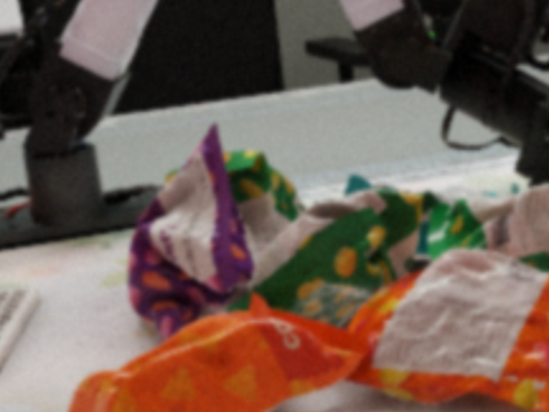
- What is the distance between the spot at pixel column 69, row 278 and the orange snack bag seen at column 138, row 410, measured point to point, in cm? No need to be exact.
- 39 cm.
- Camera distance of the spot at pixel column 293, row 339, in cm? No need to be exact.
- 76 cm.
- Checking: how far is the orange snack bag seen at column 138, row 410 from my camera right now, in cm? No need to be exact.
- 74 cm.
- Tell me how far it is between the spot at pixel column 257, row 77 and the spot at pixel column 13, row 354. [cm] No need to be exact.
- 194 cm.
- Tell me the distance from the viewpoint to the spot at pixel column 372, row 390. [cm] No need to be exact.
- 82 cm.
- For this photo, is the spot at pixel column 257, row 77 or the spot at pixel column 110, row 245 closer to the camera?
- The spot at pixel column 110, row 245.
